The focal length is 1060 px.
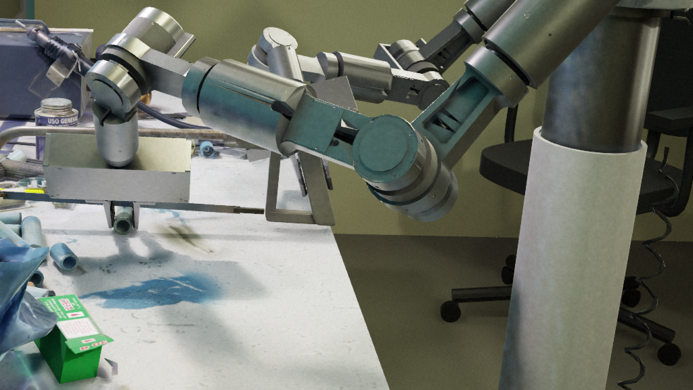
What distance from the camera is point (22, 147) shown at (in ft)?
5.52

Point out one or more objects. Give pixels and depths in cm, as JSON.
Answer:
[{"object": "grey hacksaw", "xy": [319, 199], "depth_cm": 140.3}, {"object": "short blue tube", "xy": [62, 258], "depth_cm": 122.4}]

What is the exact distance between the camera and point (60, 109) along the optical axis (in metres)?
1.59

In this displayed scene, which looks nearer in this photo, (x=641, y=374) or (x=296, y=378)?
(x=296, y=378)

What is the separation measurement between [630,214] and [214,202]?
0.59m

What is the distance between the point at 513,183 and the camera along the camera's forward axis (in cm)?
270.6

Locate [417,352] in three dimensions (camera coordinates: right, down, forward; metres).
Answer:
(0.185, 0.408, 2.747)

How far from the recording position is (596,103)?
1416 mm

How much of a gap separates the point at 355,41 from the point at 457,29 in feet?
5.03

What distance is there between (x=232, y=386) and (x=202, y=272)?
278 mm

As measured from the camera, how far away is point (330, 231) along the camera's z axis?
4.696 ft

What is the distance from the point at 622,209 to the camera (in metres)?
1.46

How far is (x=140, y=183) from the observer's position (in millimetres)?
1233

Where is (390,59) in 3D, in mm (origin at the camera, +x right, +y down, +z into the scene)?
(77, -235, 1830)

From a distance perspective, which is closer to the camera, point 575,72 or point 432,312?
point 575,72

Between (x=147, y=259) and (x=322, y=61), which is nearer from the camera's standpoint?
(x=147, y=259)

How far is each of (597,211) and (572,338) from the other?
0.19 metres

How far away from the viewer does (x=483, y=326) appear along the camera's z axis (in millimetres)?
2931
